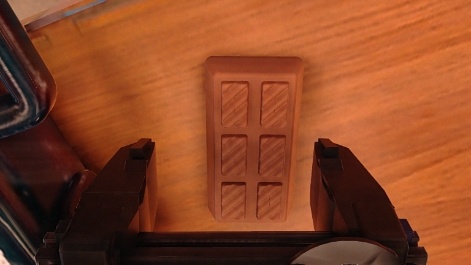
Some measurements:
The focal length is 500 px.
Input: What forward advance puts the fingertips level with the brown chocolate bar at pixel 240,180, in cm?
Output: About 1.3 cm
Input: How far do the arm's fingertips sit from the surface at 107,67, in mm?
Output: About 59 mm
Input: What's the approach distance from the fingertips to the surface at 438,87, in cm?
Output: About 2.4 cm
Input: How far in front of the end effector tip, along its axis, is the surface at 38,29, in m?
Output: About 0.023 m
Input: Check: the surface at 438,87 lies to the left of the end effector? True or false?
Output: False
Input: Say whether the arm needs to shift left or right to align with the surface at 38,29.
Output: Left
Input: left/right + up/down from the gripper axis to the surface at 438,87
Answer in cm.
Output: Right: 7.4 cm and up: 2.2 cm
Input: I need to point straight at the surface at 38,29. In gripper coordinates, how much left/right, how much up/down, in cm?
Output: Left: 6.7 cm and up: 4.3 cm
